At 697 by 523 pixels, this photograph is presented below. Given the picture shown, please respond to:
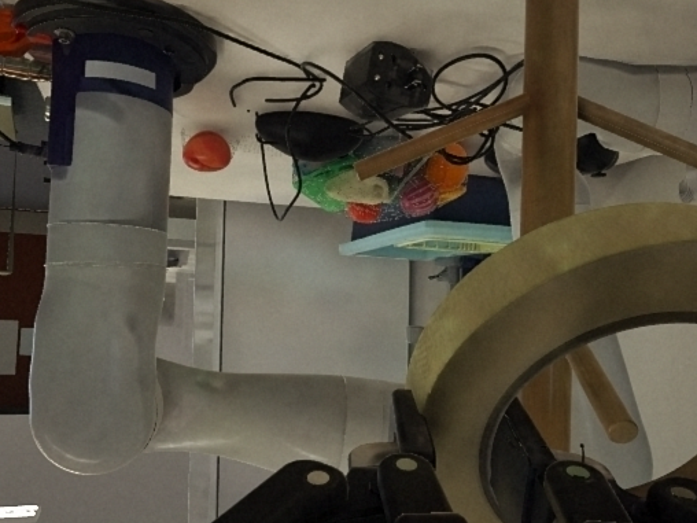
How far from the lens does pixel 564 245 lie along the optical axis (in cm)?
14.3

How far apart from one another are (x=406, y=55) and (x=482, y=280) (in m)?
0.41

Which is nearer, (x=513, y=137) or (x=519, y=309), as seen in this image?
(x=519, y=309)

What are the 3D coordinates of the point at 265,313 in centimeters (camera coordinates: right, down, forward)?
(-18.5, 11.7, 135.8)

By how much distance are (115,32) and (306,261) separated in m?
0.95

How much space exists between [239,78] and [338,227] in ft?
2.74

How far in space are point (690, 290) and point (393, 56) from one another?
42.6cm

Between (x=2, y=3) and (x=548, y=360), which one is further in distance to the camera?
(x=2, y=3)

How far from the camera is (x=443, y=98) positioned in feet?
2.13

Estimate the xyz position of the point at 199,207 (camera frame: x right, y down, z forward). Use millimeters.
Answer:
(-325, -116, 1339)

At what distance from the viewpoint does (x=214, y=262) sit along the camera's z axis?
1.33 m

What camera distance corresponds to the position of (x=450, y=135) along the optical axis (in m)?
0.28

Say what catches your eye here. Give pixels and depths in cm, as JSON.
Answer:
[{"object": "wooden stand", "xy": [545, 173], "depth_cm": 26.6}, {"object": "red tomato toy", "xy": [199, 151], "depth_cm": 75.7}, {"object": "travel adapter", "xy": [379, 74], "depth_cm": 51.2}, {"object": "light blue rack", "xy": [409, 245], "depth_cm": 106.6}]

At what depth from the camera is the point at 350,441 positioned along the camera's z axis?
1.582 ft

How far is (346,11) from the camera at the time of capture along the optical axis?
47.0 cm

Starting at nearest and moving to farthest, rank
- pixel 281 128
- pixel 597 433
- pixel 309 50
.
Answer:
1. pixel 597 433
2. pixel 309 50
3. pixel 281 128

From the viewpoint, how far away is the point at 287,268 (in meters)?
1.39

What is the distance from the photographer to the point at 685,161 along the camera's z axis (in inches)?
10.80
